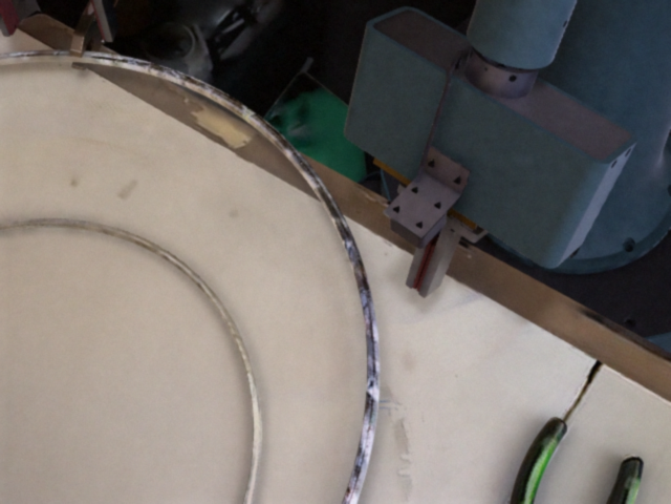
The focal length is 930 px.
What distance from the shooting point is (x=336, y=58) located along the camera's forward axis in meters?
1.49

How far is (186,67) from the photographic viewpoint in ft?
4.93

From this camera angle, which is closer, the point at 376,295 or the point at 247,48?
the point at 376,295

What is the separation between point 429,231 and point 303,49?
1054 millimetres

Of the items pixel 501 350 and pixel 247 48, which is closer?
pixel 501 350

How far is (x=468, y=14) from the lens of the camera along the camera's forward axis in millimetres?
1516

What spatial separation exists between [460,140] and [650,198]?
543mm

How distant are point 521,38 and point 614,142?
0.07 m

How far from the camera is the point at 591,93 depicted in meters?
0.80

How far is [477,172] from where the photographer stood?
0.50 metres

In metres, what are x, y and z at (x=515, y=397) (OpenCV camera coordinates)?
(0.115, 0.093, 0.592)

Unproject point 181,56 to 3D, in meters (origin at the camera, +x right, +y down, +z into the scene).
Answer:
(-0.250, -0.319, 1.514)

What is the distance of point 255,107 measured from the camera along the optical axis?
1452mm

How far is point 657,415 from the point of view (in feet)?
1.90

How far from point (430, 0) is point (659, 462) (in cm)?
111.3

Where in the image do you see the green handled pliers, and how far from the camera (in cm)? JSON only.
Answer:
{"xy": [541, 447], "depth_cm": 55.9}

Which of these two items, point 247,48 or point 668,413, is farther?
point 247,48

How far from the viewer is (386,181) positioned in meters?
1.05
